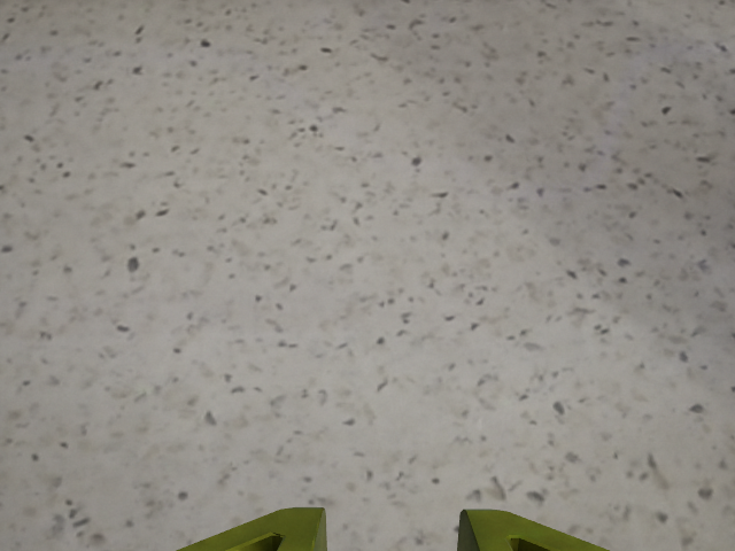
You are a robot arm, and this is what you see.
Along the gripper's pointing direction, the surface at (698, 257) lies ahead of the fingertips by 6 inches.
Measured left/right from the fingertips, the surface at (699, 493) sits 3 inches right.
To reach the surface at (504, 497), the hand has to go right.
I need to move sideways to line up with the surface at (698, 257), and the move is 4 inches right.
